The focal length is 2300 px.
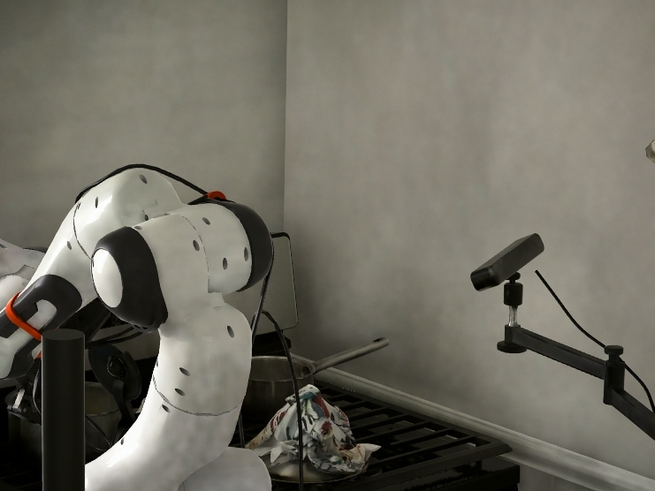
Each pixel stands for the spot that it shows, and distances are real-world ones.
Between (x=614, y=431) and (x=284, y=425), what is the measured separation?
532 mm

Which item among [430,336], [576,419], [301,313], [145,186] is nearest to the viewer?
[145,186]

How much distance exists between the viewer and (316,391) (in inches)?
139.39

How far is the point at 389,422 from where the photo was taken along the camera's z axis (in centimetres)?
381.0

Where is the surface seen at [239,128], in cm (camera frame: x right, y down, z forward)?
(-15.6, -20.8, 409.3)

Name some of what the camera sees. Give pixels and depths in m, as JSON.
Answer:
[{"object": "floral white cloth", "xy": [332, 435], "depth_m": 3.520}, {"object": "stove grates", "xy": [470, 456], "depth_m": 3.634}]

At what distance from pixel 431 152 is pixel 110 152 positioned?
0.546 metres

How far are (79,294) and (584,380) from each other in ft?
3.776

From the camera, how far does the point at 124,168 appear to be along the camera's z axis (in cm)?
276.1

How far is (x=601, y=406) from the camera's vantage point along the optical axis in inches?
143.61

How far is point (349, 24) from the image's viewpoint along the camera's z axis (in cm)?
398.8

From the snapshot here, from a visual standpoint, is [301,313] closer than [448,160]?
No

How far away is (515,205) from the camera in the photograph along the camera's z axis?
3.735m

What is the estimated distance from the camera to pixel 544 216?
3.689 metres

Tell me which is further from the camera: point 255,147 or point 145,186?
point 255,147

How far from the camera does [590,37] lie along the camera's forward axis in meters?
3.559

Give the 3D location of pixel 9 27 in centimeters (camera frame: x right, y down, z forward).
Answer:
(-51.7, -35.4, 373.8)

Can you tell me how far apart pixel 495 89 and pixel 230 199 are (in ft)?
1.992
